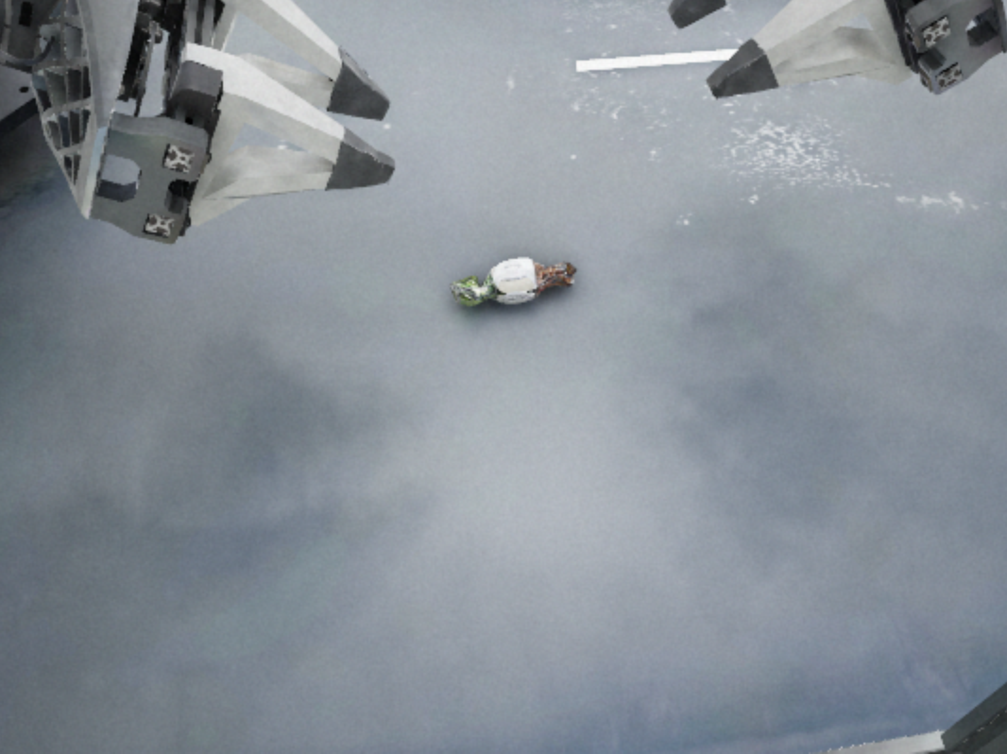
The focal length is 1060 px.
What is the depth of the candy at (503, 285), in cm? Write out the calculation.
True span ≈ 6.1 cm
Edges: (455, 301), (570, 263)
Span in the image = sqrt((570 - 455)^2 + (301 - 263)^2) = 121 px
Depth = focal length * true span / span in the image = 1060 * 6.1 / 121 = 53.4 cm
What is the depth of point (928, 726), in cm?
42.9
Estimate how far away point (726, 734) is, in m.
0.423
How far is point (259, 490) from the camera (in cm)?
47.1
